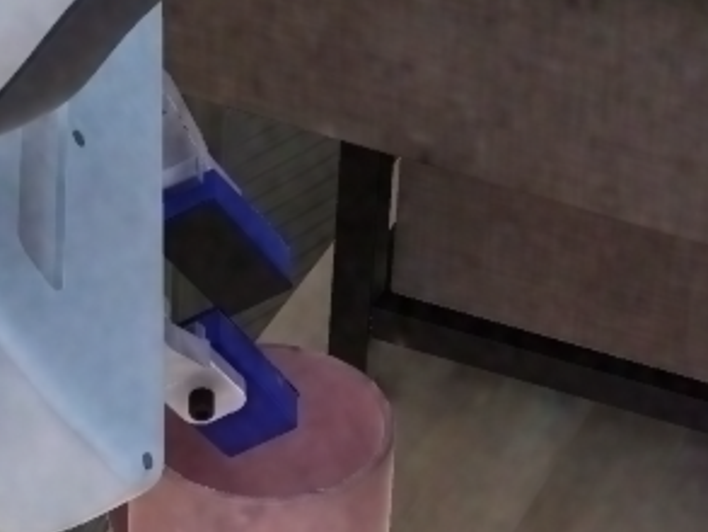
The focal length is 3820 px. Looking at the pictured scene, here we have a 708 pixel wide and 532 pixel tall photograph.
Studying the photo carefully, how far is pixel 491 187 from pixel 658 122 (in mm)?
293

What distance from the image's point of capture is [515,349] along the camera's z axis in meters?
1.269

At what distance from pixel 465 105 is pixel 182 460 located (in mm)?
236

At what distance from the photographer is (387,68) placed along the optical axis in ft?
3.199

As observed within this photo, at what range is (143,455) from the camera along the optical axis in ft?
2.514

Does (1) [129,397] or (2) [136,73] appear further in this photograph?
(2) [136,73]

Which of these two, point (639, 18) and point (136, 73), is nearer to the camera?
point (136, 73)

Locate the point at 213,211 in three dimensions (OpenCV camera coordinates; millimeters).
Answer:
(-32, -12, 873)

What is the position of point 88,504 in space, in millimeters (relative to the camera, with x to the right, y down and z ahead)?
(-53, 48, 767)

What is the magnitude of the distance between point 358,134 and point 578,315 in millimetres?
278

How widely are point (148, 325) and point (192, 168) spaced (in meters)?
0.091

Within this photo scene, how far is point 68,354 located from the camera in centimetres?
75.5

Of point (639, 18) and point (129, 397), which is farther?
point (639, 18)

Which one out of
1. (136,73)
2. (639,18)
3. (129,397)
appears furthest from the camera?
(639,18)

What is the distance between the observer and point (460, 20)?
0.957 m

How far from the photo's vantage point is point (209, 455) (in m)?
1.175

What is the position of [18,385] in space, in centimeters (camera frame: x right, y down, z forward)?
(-6.5, 2.3, 74.5)

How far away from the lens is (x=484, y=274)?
4.136 ft

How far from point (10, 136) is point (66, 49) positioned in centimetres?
15.1

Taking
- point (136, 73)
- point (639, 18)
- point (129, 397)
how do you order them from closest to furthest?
1. point (129, 397)
2. point (136, 73)
3. point (639, 18)

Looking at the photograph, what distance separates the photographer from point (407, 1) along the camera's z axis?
960 millimetres

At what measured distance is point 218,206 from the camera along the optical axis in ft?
2.862
